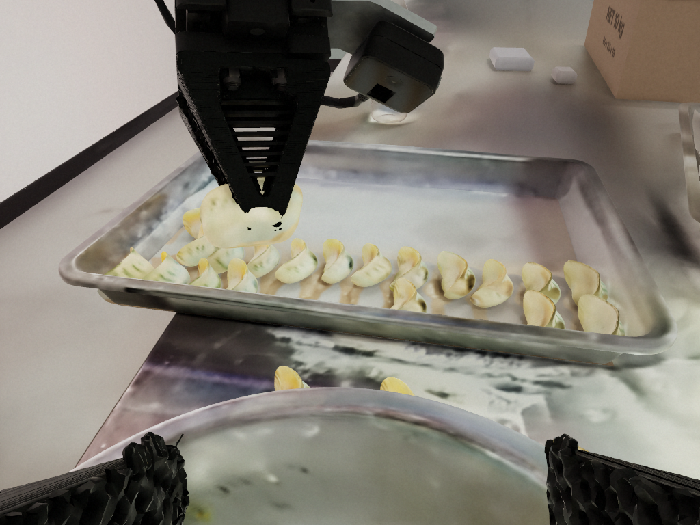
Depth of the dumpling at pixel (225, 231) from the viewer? 0.247 m
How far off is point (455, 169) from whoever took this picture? 0.653 m
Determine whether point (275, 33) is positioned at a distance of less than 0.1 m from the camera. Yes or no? no
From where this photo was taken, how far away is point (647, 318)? 0.380 m
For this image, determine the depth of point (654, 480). 0.064 m
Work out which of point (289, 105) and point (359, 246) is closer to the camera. point (289, 105)
